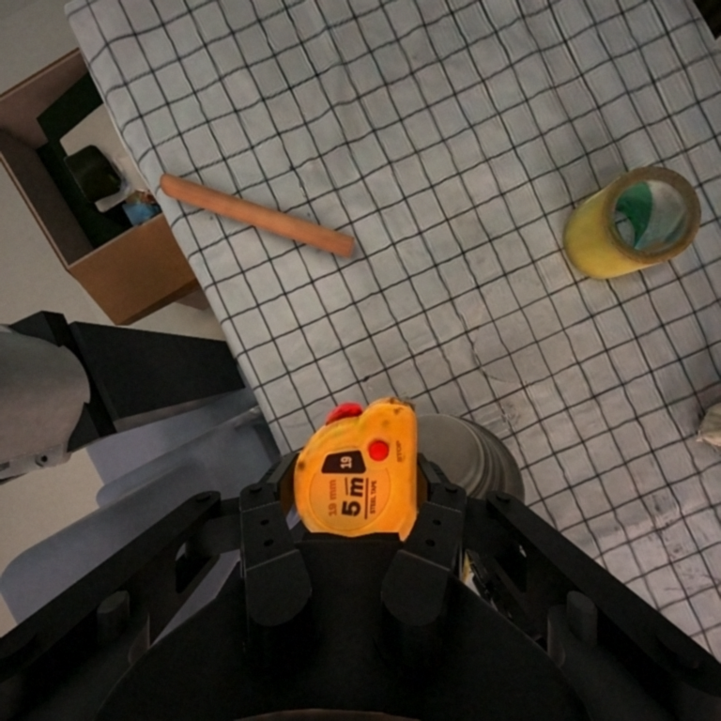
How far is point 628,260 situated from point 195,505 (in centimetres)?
42.1

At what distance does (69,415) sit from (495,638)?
1.425 ft

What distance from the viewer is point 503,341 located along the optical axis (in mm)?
300

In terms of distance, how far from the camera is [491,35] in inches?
11.66

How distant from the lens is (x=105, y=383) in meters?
0.306

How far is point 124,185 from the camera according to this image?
0.511 metres

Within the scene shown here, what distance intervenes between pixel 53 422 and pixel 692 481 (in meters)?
0.777

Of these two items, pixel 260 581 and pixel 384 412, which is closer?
pixel 260 581

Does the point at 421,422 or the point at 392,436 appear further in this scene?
the point at 421,422

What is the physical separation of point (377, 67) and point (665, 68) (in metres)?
0.361

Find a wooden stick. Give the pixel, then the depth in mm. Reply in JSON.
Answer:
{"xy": [329, 240], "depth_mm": 275}

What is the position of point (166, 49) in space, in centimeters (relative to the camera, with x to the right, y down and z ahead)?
(-25.0, -40.1, 30.0)

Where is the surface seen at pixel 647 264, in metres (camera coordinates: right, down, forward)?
(0.309, -0.104, 0.251)

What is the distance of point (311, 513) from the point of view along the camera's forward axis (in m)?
0.120

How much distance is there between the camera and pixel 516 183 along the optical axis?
297 millimetres

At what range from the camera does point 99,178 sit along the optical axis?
0.479 m

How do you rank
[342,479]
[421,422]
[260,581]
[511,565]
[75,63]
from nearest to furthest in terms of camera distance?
1. [260,581]
2. [511,565]
3. [342,479]
4. [421,422]
5. [75,63]

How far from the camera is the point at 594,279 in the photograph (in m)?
0.299
